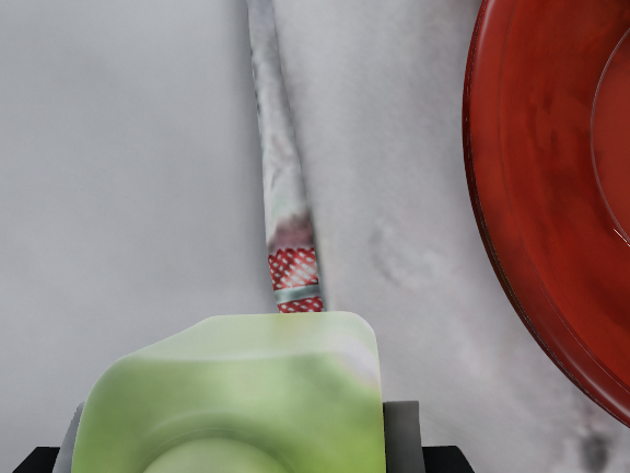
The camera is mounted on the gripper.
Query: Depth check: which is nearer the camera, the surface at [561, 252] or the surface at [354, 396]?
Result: The surface at [354, 396].
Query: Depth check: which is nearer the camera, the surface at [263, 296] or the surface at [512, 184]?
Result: The surface at [512, 184].
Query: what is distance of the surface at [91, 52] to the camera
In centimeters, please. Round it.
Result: 27 centimeters.
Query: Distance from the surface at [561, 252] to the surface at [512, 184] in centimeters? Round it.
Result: 3 centimeters.
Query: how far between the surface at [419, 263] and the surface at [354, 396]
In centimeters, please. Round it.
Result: 13 centimeters.
